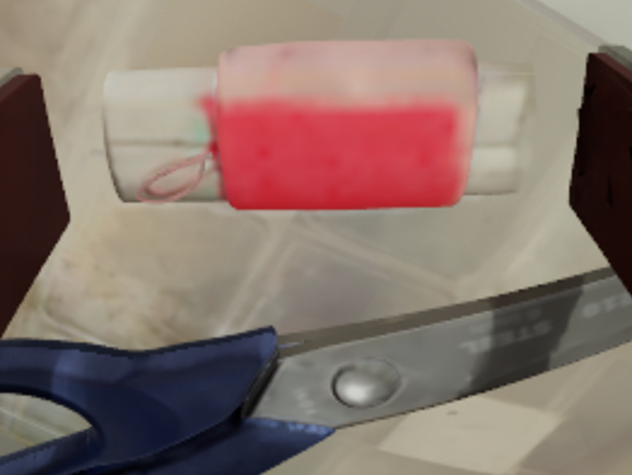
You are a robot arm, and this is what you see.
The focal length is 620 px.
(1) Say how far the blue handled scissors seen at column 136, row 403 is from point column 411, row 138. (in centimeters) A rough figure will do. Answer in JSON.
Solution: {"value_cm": 6}
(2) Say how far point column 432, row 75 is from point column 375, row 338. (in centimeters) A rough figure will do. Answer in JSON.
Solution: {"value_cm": 4}
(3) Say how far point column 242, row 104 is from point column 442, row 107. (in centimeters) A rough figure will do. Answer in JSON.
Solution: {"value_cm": 2}
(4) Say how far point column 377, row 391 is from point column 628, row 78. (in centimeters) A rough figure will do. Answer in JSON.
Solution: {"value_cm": 6}
